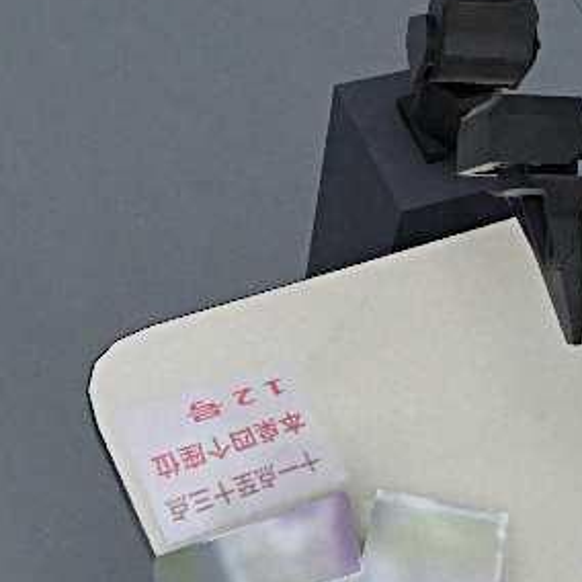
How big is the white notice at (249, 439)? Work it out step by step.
Physical size ≈ 12.7 cm
Opposite edges: (141, 480), (315, 415)
Size in the image = √((315 − 141)² + (480 − 415)²) = 186 px
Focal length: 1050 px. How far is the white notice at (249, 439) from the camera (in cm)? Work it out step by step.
Depth = focal length × physical size ÷ size in the image = 1050 × 12.7 ÷ 186 = 71.7 cm
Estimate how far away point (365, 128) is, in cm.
86.4
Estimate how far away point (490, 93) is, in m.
0.81
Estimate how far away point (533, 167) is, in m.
0.42
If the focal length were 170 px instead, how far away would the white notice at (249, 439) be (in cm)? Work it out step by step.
Depth = focal length × physical size ÷ size in the image = 170 × 12.7 ÷ 186 = 11.6 cm
